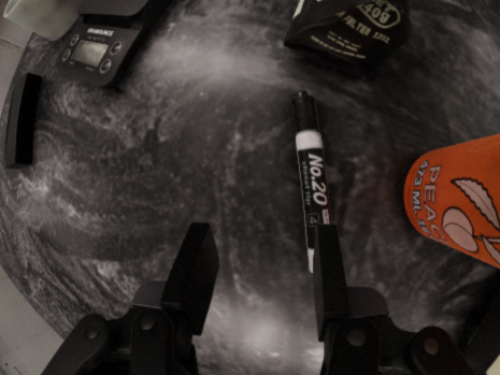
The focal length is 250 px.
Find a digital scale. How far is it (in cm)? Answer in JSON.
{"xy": [98, 46], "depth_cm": 15.9}
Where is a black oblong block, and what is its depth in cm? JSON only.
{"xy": [22, 157], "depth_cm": 16.7}
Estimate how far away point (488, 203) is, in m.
0.070
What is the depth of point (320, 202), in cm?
15.2
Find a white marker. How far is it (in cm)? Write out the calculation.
Location: (312, 202)
Edges: (303, 203), (329, 200)
Span in pixels = sqrt((329 - 303)**2 + (203 - 200)**2) = 26 px
Real span ~ 1.7 cm
Depth = focal length * real span / span in pixels = 250 * 1.7 / 26 = 16.3 cm
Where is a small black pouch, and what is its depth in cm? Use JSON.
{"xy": [334, 31], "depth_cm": 12.7}
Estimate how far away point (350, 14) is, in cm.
10.8
